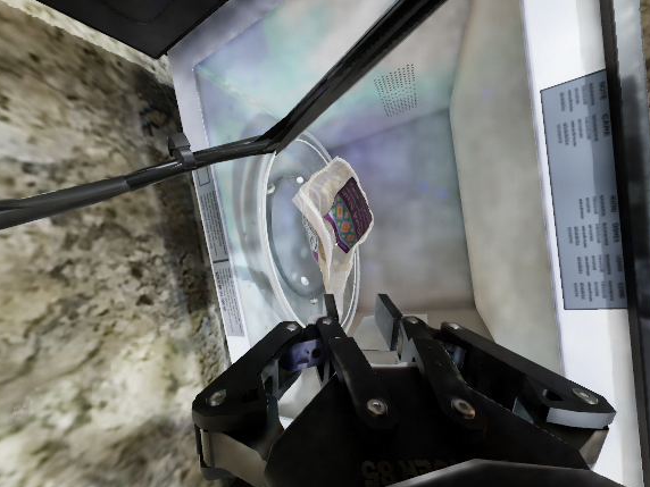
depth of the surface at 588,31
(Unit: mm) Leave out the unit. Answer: 105
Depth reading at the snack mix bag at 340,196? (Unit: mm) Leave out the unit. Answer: 283
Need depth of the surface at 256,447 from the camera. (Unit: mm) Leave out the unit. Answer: 60
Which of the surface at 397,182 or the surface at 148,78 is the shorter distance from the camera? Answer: surface at 148,78
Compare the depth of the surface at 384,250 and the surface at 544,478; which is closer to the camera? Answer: surface at 544,478
